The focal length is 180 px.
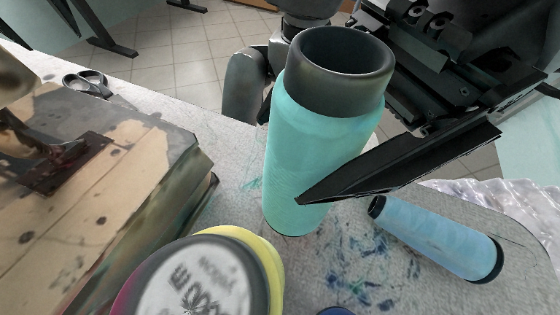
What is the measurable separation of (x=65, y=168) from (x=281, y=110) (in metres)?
0.188

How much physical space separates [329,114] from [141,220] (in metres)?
0.158

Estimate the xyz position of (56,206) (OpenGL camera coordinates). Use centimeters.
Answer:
(-15.9, -3.5, -12.7)

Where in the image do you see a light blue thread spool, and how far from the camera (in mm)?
(460,255), 168 mm

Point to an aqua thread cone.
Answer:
(307, 149)

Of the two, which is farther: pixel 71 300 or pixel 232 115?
pixel 232 115

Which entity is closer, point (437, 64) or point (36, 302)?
point (437, 64)

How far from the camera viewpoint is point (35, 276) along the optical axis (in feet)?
0.349

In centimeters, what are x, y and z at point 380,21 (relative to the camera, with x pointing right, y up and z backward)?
(5.0, 6.7, -8.8)

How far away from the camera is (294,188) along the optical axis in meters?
0.098

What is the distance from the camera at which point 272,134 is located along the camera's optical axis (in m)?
0.083

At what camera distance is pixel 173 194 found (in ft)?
0.528

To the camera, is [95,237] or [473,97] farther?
[95,237]

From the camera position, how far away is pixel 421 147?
65 mm

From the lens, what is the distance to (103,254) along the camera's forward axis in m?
0.114

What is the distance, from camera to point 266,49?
0.407 meters

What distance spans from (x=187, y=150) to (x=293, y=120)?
127 millimetres

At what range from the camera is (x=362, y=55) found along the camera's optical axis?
69 mm

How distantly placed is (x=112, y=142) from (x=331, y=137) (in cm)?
19.0
